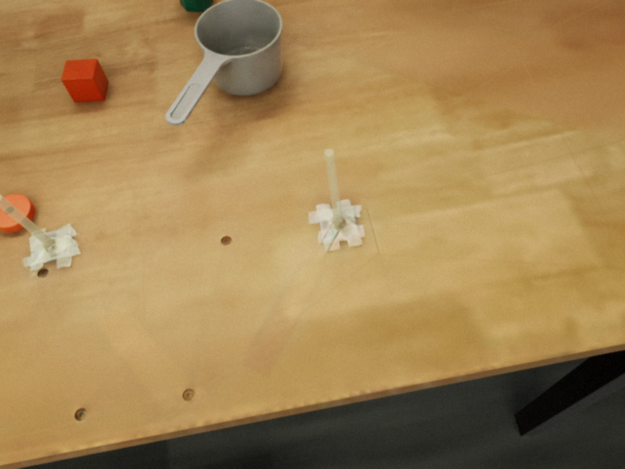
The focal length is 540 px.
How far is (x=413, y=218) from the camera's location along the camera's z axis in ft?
1.571

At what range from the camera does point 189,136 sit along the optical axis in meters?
0.538

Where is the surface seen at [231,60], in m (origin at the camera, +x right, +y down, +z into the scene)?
(-0.076, -0.163, 0.507)

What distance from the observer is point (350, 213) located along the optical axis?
481 mm

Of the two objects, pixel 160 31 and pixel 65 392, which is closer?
pixel 65 392

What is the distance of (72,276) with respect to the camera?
1.527ft

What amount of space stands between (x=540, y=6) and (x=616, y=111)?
164 mm

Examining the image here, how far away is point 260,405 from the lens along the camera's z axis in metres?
0.404

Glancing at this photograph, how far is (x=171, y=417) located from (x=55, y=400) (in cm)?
9.2

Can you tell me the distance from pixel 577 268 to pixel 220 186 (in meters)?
0.319

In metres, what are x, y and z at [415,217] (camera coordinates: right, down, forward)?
(0.091, -0.015, 0.479)

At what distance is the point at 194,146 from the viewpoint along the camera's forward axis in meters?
0.531

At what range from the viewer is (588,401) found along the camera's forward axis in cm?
77.0

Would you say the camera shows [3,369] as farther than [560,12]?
No

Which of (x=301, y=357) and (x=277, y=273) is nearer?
(x=301, y=357)

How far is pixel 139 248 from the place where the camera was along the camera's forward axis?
0.476 metres

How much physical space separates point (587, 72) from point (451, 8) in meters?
0.165
